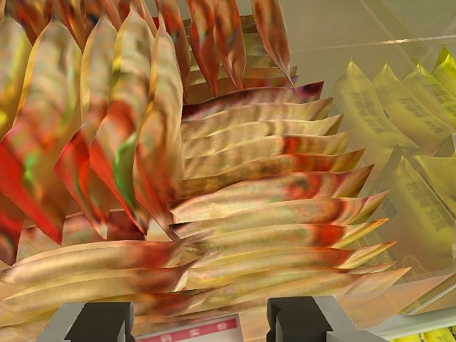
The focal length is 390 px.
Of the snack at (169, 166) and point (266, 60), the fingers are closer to the snack at (169, 166).
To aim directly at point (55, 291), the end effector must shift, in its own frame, down.
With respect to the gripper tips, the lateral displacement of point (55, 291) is 6.7 centimeters to the left.
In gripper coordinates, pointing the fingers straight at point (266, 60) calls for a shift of 5.7 centimeters to the right and 9.4 centimeters up.
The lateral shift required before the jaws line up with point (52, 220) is 7.5 centimeters to the left.
